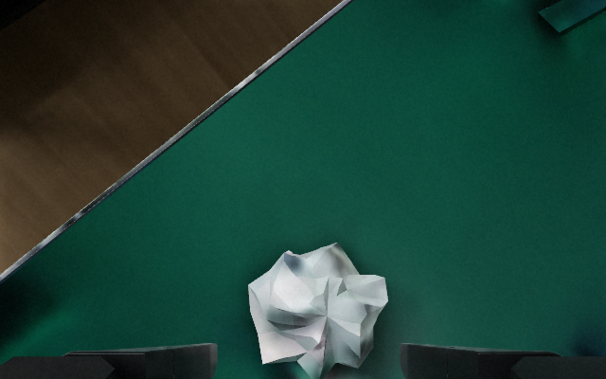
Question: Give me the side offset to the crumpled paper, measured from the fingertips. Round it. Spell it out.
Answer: right by one centimetre

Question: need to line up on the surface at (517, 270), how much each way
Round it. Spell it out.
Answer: right by seventeen centimetres, up by one centimetre

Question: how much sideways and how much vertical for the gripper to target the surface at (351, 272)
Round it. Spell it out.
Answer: right by three centimetres, up by two centimetres

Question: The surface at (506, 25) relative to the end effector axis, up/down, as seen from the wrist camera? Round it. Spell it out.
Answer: up by twenty centimetres

